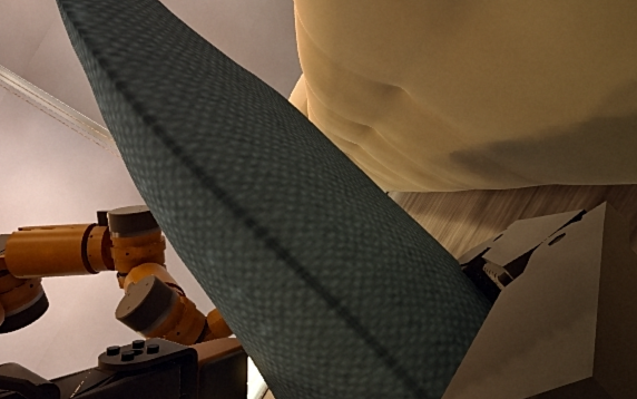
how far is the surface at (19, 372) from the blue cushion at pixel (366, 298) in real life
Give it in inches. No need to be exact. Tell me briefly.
roughly 4 inches
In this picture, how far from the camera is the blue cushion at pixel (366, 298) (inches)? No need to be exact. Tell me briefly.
It's roughly 4 inches from the lens.
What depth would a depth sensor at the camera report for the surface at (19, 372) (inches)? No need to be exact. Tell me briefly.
The depth is 4 inches.
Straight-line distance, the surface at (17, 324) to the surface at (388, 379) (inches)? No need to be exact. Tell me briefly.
Looks like 39 inches.
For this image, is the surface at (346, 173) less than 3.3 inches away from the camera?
no
